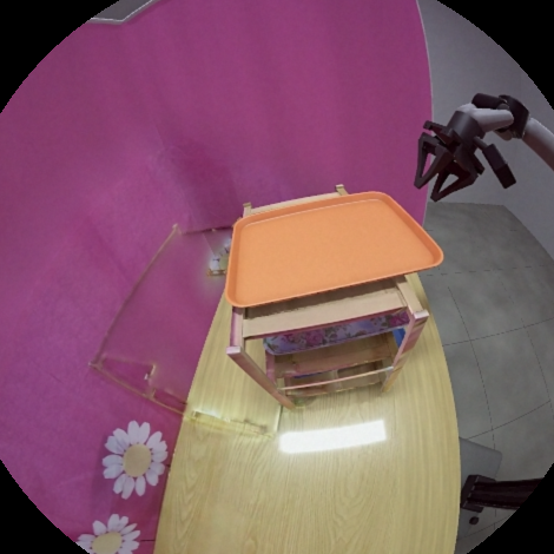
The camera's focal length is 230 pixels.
> Out of the wooden tray rack located at (264, 322) and the orange tray located at (272, 250), which one is the farther away?
The orange tray.
> Give the 3D distance separating the wooden tray rack located at (264, 322) and the orange tray located at (272, 250).
Around 0.128 m.
> Of the spot at pixel (400, 296) and the spot at pixel (377, 204), is the latter farther from the camera?
Yes.
> For my depth test, please say which of the spot at pixel (529, 317) and the spot at pixel (347, 356) is the farther object.
The spot at pixel (529, 317).
> What distance is the spot at pixel (236, 358) from the camera at?
Around 0.237 m.
